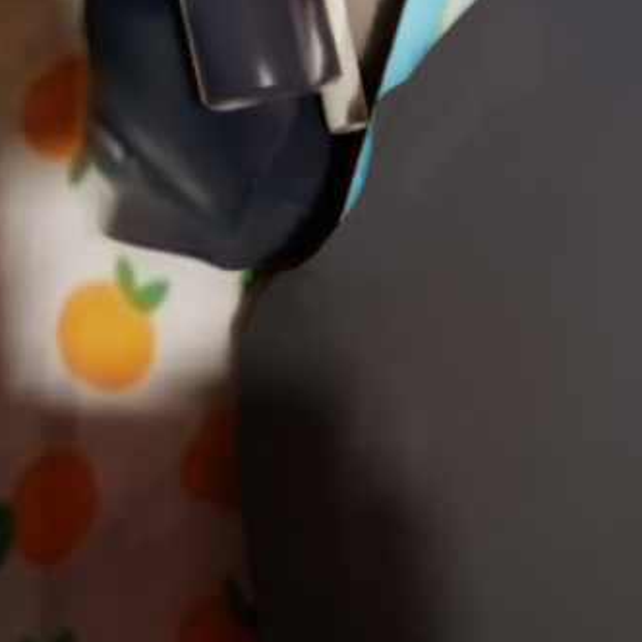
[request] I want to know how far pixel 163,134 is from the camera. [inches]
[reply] Roughly 11.4 inches.
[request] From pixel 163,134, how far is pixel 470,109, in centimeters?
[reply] Estimated: 6.2 centimeters.
